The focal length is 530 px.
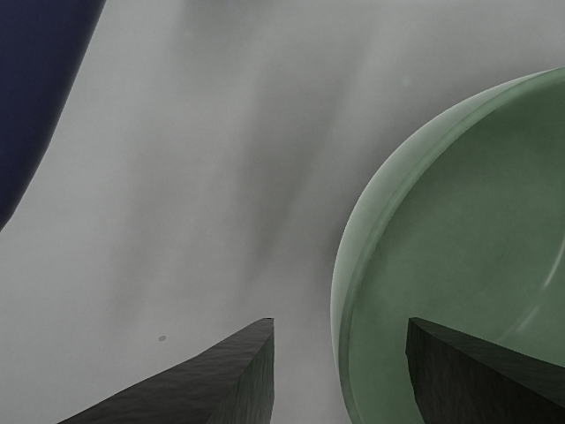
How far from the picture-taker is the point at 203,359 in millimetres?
91

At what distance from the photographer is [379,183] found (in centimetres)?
12.9

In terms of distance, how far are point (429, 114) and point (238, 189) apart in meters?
0.069

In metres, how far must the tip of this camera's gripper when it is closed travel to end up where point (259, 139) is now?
0.063

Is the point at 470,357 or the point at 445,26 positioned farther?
the point at 445,26

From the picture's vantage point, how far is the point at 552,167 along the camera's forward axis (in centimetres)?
18.0

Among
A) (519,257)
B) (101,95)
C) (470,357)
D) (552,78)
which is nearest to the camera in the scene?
(470,357)

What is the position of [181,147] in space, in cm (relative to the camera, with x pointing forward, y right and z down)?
(15.6, -3.0, -1.9)

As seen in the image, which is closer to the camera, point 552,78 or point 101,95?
point 552,78

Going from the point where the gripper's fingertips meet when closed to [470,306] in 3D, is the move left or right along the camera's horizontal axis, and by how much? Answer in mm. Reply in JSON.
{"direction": "right", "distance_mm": 56}

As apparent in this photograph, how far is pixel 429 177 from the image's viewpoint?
173mm

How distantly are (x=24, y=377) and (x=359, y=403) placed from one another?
4.04 inches

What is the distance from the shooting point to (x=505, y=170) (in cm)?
18.1

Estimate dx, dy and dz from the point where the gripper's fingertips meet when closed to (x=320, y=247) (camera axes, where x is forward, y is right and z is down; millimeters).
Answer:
(50, -1, -16)

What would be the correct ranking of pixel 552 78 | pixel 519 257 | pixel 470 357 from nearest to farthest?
pixel 470 357 < pixel 552 78 < pixel 519 257

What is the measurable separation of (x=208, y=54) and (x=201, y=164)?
0.105 feet

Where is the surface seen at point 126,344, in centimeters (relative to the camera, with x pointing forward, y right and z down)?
(17.1, -5.0, 4.3)

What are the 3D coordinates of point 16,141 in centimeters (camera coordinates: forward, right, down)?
(5.5, -2.7, -0.7)

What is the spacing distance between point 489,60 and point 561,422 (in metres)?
0.138

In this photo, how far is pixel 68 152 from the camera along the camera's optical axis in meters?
0.147

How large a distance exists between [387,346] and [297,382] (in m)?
0.038

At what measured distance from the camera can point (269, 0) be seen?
0.492ft

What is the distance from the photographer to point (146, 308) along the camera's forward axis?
0.169m

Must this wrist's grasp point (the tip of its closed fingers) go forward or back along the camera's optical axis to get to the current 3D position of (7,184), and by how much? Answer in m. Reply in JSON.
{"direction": "back", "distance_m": 0.075}

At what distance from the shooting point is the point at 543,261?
0.642 feet

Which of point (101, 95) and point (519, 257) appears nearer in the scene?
point (101, 95)

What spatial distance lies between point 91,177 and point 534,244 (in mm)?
154
